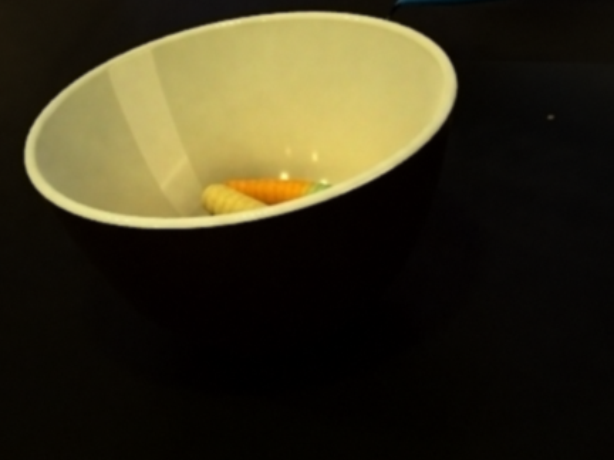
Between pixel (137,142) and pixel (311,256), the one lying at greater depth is pixel (137,142).
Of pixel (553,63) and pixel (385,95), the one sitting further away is pixel (553,63).
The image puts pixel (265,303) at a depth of 39 cm.
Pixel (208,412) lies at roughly 42 cm from the camera.
